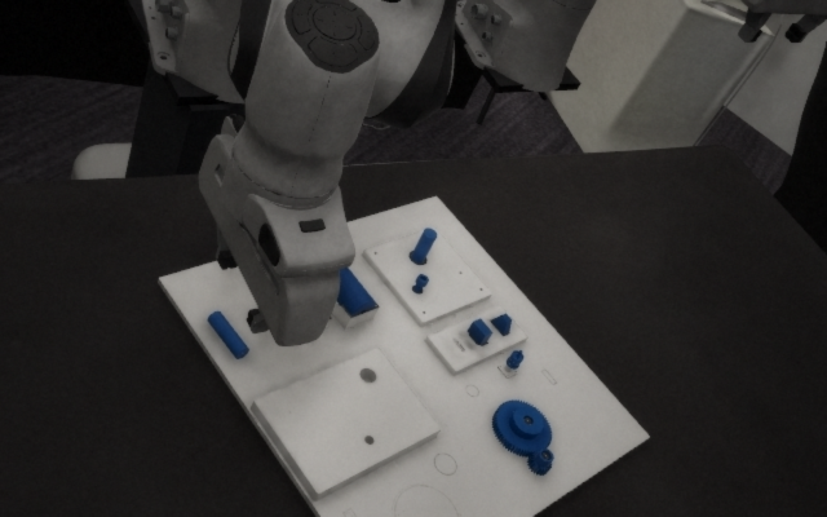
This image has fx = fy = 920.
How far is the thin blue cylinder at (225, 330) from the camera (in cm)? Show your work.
True size ≈ 5.2 cm
Edges: (212, 313), (244, 356)
Size in pixels = √((244 − 212)² + (356 − 313)²) = 54 px
Depth = focal length × true size / size in pixels = 920 × 5.2 / 54 = 88.6 cm
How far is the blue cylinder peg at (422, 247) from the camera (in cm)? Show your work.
True size ≈ 4.4 cm
Edges: (416, 262), (432, 228)
Size in pixels = √((432 − 416)² + (262 − 228)²) = 38 px
Depth = focal length × true size / size in pixels = 920 × 4.4 / 38 = 106.5 cm
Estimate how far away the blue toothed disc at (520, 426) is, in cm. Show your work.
True size ≈ 6.0 cm
Edges: (507, 400), (533, 452)
Size in pixels = √((533 − 507)² + (452 − 400)²) = 58 px
Depth = focal length × true size / size in pixels = 920 × 6.0 / 58 = 95.2 cm
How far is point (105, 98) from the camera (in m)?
2.18
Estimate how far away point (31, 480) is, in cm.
72.6
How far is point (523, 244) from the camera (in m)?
1.16
